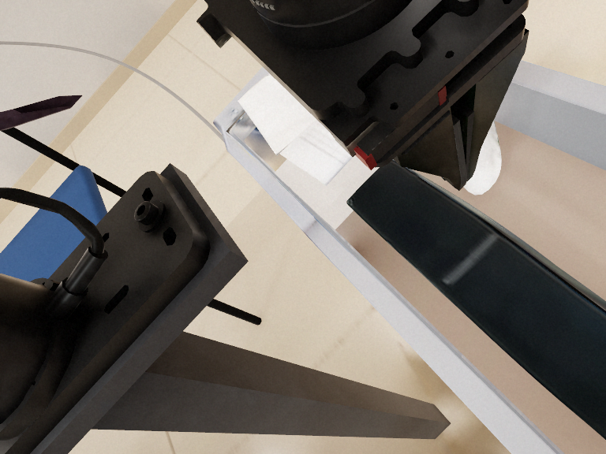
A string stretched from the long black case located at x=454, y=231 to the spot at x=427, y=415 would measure 55.0 centimetres.
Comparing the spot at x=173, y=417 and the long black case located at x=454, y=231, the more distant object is the spot at x=173, y=417.
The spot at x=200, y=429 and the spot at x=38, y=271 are 71.0 centimetres apart.
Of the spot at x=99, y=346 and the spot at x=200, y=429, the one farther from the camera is the spot at x=200, y=429.
